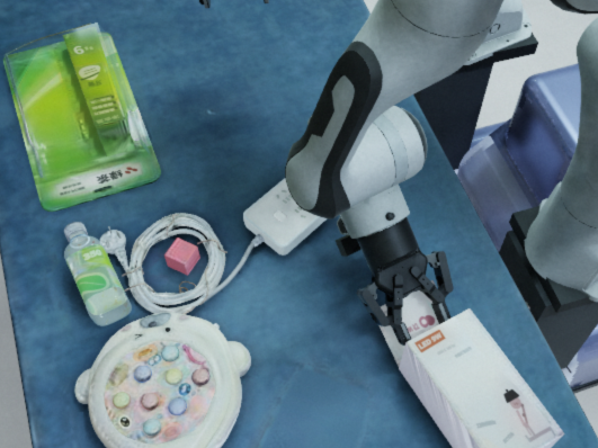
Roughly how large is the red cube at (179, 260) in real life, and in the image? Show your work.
Physical size ~ 4.7 cm
Opposite edges: (175, 270), (189, 242)
Size in the image = sqrt((189 - 175)**2 + (270 - 242)**2) = 31 px
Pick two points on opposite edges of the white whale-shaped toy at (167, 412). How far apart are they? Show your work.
Physical size ~ 20.5 cm
Opposite edges: (104, 444), (244, 374)
Size in the image = sqrt((244 - 104)**2 + (444 - 374)**2) = 157 px
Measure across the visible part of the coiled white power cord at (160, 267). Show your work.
Physical size ~ 15.5 cm
Opposite edges: (121, 275), (225, 255)
Size in the image = sqrt((225 - 121)**2 + (275 - 255)**2) = 106 px
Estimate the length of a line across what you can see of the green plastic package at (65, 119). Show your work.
Physical size ~ 19.3 cm
Opposite edges: (21, 132), (134, 99)
Size in the image = sqrt((134 - 21)**2 + (132 - 99)**2) = 118 px
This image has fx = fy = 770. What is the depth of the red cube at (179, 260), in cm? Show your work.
Distance from the camera = focal length * physical size / size in the image = 770 * 4.7 / 31 = 116.7 cm
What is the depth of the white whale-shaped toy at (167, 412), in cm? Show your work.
Distance from the camera = focal length * physical size / size in the image = 770 * 20.5 / 157 = 100.5 cm
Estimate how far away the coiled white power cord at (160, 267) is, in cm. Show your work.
Distance from the camera = focal length * physical size / size in the image = 770 * 15.5 / 106 = 112.6 cm
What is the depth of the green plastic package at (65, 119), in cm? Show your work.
Distance from the camera = focal length * physical size / size in the image = 770 * 19.3 / 118 = 125.9 cm
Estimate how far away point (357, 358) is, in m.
1.10
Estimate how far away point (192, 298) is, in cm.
112.1
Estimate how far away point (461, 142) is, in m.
1.62
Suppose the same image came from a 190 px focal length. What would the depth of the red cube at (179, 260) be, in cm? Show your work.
Distance from the camera = focal length * physical size / size in the image = 190 * 4.7 / 31 = 28.8 cm
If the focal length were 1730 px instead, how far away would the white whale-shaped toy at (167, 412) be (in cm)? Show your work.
Distance from the camera = focal length * physical size / size in the image = 1730 * 20.5 / 157 = 225.9 cm
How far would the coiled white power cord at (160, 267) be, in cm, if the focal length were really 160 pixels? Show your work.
Distance from the camera = focal length * physical size / size in the image = 160 * 15.5 / 106 = 23.4 cm
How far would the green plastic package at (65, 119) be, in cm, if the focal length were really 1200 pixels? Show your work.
Distance from the camera = focal length * physical size / size in the image = 1200 * 19.3 / 118 = 196.3 cm
